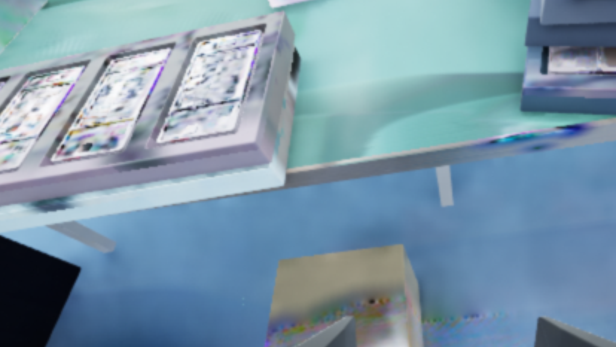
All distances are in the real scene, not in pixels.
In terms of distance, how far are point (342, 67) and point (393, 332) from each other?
51.1 centimetres

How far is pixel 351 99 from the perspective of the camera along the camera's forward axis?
39.4 cm

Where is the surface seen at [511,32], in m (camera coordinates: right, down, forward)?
(0.234, -0.161, 0.363)

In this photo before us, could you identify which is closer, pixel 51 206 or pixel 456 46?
pixel 456 46

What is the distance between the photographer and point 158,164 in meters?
0.354

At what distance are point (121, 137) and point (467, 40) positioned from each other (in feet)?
1.202

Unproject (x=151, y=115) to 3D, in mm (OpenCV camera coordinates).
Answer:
(-129, -48, 393)

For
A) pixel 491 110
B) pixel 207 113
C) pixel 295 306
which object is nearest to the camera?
pixel 491 110

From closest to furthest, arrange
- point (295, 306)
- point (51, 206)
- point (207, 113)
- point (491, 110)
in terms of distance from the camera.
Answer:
point (491, 110), point (207, 113), point (51, 206), point (295, 306)

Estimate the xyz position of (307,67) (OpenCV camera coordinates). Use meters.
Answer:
(0.014, -0.124, 0.460)

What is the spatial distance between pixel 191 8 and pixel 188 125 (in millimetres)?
382

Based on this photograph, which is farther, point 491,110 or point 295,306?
point 295,306

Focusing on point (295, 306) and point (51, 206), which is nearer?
point (51, 206)

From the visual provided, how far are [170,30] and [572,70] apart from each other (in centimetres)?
57.5

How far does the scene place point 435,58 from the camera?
383 millimetres

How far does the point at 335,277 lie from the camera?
78.0 cm

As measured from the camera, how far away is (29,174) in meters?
0.399

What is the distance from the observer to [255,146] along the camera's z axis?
31.8 cm

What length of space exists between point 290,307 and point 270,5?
575 mm

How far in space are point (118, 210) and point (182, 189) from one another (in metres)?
0.081

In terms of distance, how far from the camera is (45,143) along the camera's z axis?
0.425 m

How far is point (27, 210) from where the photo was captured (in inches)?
16.73

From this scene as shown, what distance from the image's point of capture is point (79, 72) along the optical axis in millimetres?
512
